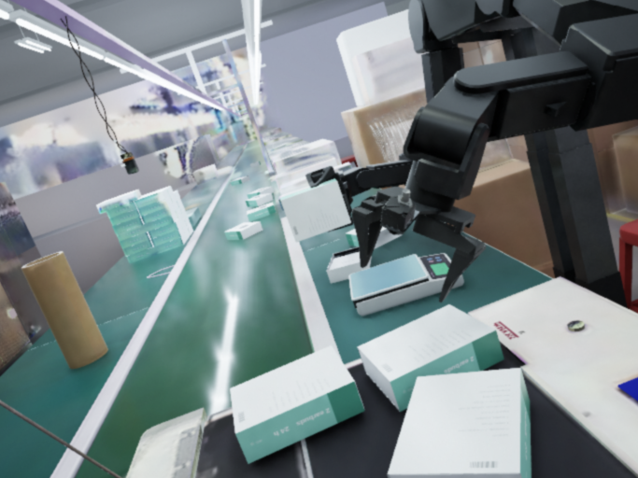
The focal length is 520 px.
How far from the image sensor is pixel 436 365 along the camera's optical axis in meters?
0.53

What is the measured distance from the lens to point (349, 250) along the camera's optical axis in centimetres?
129.2

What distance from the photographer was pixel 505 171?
71.95 inches

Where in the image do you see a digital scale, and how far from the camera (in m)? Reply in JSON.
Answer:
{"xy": [407, 282], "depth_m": 0.947}

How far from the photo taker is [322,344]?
91.2 centimetres

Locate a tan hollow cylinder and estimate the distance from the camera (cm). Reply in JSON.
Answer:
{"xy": [63, 302], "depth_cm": 119.0}

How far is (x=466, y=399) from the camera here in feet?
1.48

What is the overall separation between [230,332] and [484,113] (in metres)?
0.77

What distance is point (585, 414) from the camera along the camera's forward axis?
1.415 feet

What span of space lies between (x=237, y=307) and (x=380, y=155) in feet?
3.60

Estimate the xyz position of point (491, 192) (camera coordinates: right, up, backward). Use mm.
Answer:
(599, 160, -1778)

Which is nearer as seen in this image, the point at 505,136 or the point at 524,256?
the point at 505,136

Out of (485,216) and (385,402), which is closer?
(385,402)

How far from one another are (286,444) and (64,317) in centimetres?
86.5

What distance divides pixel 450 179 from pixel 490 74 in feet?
0.43

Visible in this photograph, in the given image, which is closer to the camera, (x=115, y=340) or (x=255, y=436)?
(x=255, y=436)

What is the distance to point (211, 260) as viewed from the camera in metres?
1.86

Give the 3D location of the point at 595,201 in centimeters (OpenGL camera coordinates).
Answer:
(60.4, 8.3, -111.6)

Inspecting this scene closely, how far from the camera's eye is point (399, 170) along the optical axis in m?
1.28
